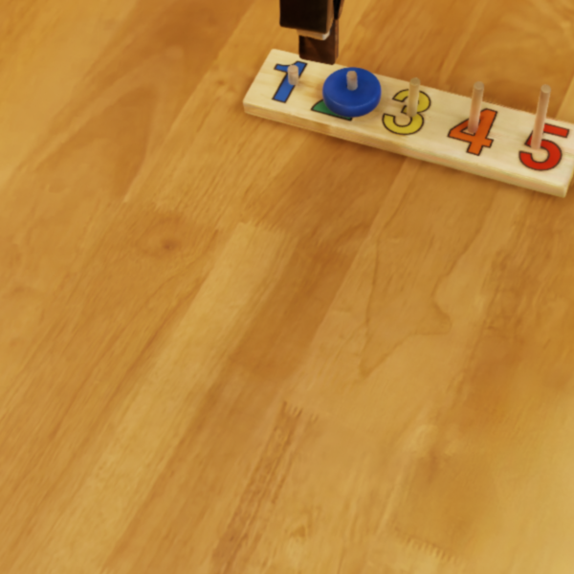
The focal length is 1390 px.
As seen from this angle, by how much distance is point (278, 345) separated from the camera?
80.7 centimetres

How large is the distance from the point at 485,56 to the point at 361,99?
107 mm

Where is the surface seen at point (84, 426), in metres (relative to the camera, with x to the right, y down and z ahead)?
(-0.113, 0.078, 0.779)

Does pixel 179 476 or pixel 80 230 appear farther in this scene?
pixel 80 230

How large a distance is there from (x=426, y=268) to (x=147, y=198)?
181mm

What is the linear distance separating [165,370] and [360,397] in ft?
0.370

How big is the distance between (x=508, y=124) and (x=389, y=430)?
233 mm

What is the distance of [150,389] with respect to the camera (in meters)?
0.792

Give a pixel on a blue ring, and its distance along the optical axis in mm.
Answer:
[364,100], 891 mm

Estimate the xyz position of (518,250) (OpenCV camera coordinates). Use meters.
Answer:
(0.140, -0.022, 0.844)

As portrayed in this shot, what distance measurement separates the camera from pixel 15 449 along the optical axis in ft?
2.530

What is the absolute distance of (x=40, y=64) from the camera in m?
0.952

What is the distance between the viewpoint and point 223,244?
853mm

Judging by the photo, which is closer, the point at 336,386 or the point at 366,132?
the point at 336,386

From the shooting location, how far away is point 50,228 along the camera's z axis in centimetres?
86.5

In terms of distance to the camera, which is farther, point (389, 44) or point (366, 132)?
point (389, 44)

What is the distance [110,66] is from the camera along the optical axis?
0.948 m

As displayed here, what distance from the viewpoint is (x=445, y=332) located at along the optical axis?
81.0cm
